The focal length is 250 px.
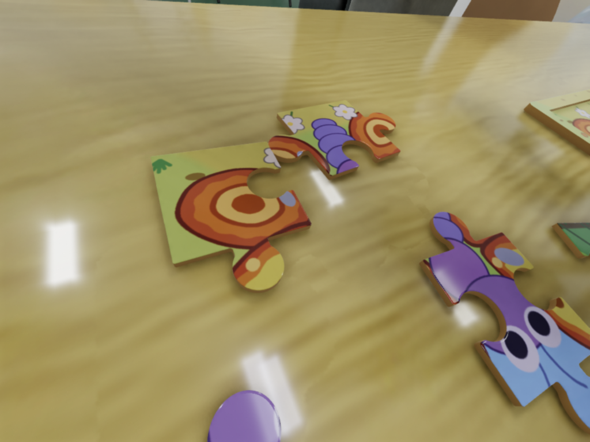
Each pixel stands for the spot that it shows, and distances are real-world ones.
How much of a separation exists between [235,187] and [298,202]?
0.071ft

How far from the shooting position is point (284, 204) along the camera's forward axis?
0.084 m

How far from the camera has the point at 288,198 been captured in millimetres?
86

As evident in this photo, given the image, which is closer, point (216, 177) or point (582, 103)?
point (216, 177)

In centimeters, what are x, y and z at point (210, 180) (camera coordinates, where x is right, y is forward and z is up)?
(-2.8, 8.4, 1.4)

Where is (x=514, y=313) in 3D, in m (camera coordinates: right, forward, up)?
(0.068, 0.077, -0.029)

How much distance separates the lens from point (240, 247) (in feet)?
0.237

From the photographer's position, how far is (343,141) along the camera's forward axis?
11.0 centimetres

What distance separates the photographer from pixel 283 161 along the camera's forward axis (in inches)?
3.89

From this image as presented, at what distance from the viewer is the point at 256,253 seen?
7.2 cm

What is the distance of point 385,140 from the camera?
117 mm

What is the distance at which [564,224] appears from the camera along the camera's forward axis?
0.107m

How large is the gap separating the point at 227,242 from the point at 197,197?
19 mm

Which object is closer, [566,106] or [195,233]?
[195,233]

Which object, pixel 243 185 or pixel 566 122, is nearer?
pixel 243 185

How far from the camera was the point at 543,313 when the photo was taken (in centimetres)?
7.9

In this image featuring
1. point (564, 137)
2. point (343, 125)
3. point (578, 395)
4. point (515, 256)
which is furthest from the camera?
point (564, 137)

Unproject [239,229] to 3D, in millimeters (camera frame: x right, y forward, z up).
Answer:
(-17, 75, -3)

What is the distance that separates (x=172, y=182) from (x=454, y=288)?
9.6 cm

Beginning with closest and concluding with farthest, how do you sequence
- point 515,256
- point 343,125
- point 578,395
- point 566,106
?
1. point 578,395
2. point 515,256
3. point 343,125
4. point 566,106

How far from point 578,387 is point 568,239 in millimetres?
63

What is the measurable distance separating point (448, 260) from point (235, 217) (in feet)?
0.237

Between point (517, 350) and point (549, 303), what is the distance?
3.0 centimetres
